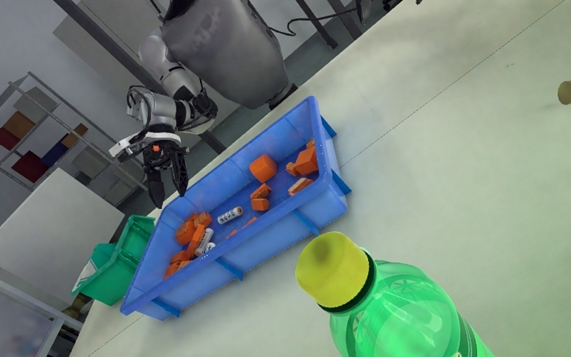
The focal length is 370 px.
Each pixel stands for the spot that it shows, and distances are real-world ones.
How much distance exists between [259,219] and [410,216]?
0.17 m

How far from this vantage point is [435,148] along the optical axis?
1.349 feet

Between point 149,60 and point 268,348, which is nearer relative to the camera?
point 268,348

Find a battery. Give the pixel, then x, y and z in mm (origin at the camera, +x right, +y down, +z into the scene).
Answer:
(223, 220), at (-105, 71, 623)

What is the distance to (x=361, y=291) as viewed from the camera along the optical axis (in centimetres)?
15.4

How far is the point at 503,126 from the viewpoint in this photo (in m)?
0.37

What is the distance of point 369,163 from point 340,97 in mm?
235

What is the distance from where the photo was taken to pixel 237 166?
66.0cm

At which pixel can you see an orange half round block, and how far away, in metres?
[266, 164], 0.618 metres

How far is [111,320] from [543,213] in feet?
2.31

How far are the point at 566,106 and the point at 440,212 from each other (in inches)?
5.74

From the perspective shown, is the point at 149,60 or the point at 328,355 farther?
the point at 149,60

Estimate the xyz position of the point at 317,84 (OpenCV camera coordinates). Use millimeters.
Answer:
(70, -203, 794)

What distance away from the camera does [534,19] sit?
0.45 meters

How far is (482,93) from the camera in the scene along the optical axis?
42.1 cm

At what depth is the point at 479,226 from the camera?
31.0 cm

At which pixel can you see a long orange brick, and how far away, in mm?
(189,251), 609 mm

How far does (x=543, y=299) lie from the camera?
9.58 inches

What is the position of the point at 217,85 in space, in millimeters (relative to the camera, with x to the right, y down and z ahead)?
(-168, -229, 907)

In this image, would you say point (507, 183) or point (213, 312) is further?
point (213, 312)
